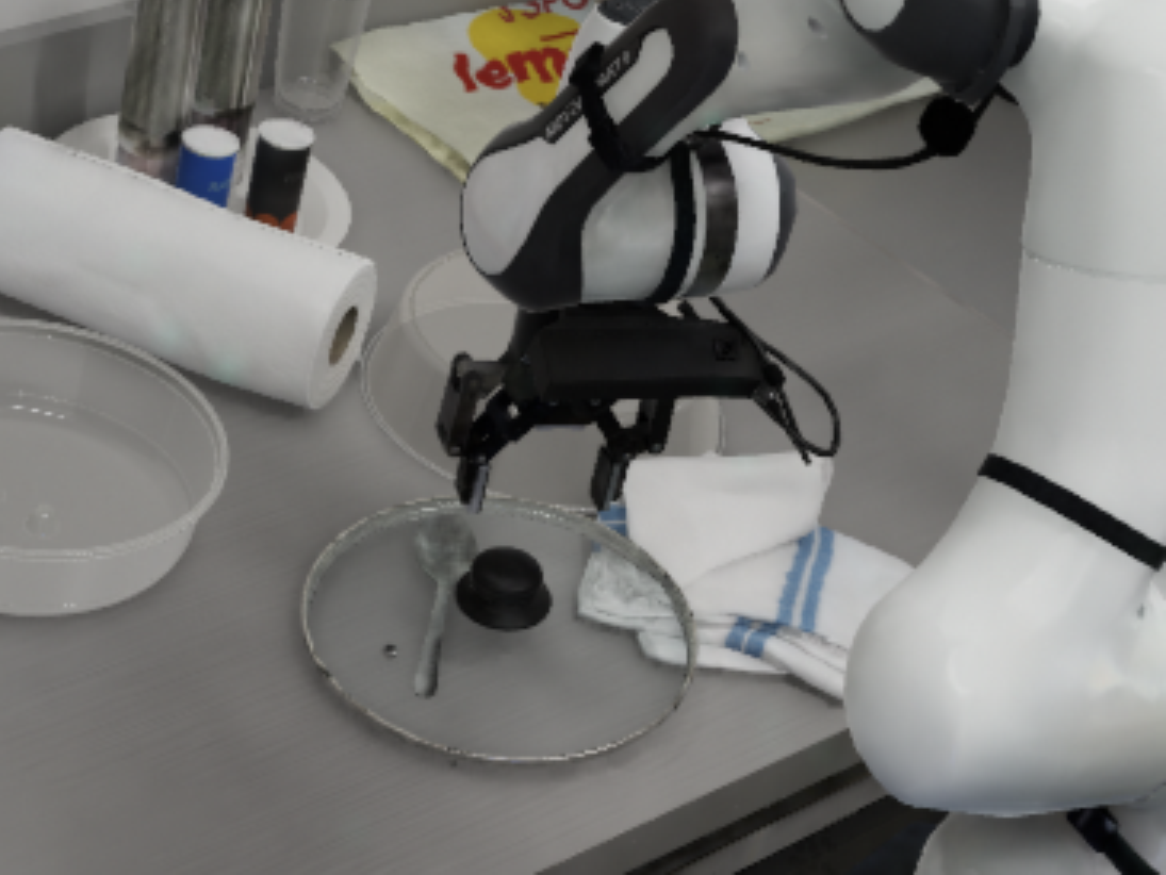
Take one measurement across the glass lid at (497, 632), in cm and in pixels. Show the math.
Physical size ≈ 24.4 cm
Edges: (303, 632), (696, 632)
Apparent size = 696 - 303 = 393 px
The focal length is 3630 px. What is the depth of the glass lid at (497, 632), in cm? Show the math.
Depth = focal length · physical size / apparent size = 3630 · 24.4 / 393 = 225.4 cm
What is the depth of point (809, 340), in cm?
262.7
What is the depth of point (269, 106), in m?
2.783
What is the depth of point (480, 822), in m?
2.109
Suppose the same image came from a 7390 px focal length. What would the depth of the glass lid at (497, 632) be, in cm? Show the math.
Depth = focal length · physical size / apparent size = 7390 · 24.4 / 393 = 458.8 cm
